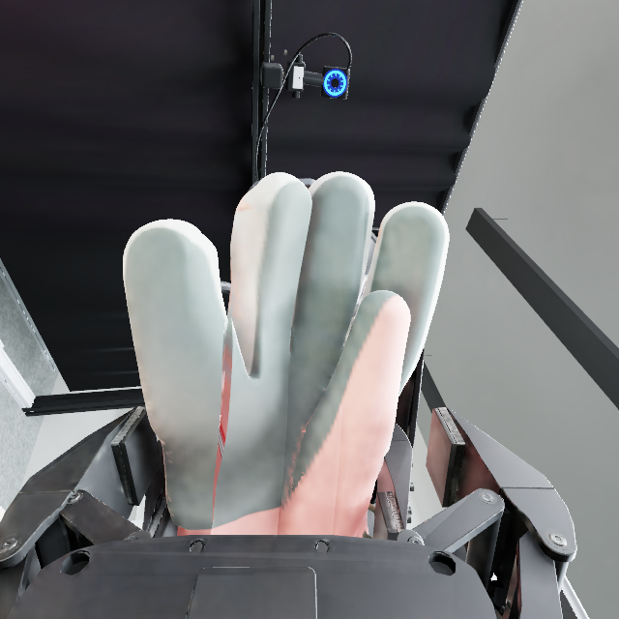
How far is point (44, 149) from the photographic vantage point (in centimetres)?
106.2

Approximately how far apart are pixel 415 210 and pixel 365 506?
11.5cm

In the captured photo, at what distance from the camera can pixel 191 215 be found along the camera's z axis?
49.16 inches

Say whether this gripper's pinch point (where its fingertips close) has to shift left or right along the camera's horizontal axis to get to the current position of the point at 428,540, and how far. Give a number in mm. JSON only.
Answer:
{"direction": "right", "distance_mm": 34}

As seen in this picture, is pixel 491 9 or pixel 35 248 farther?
pixel 35 248

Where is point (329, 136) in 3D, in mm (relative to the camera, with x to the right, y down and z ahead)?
(58, -504, 1144)

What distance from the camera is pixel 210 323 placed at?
0.126 metres

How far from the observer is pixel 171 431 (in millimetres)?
132

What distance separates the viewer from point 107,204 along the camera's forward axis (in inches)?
47.00

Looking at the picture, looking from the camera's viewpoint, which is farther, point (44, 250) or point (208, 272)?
point (44, 250)

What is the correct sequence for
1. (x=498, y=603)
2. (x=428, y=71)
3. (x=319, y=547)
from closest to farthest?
(x=319, y=547), (x=498, y=603), (x=428, y=71)

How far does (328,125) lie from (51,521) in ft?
3.929

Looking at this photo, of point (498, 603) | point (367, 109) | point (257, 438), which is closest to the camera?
point (498, 603)

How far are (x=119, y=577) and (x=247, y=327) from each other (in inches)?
3.30

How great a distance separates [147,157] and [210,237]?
304 millimetres

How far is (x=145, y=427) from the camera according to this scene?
142 millimetres

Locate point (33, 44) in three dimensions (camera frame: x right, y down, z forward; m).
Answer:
(-0.632, -0.606, 0.898)

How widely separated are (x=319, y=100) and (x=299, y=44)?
0.506 feet

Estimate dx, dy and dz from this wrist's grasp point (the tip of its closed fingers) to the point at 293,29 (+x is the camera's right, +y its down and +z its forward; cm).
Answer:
(-3.3, -72.9, 78.8)

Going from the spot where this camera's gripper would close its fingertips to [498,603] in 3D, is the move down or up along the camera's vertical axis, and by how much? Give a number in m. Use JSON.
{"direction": "down", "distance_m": 0.041}

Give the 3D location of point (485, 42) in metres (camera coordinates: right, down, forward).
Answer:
(0.476, -0.725, 1.064)

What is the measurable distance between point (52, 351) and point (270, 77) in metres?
1.331

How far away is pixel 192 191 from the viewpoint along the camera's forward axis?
4.015ft

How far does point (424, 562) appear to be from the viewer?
6.7cm

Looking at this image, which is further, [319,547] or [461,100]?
[461,100]

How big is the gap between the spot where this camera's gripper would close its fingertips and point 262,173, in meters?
1.073

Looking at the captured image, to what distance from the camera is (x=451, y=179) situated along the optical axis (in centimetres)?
131.1
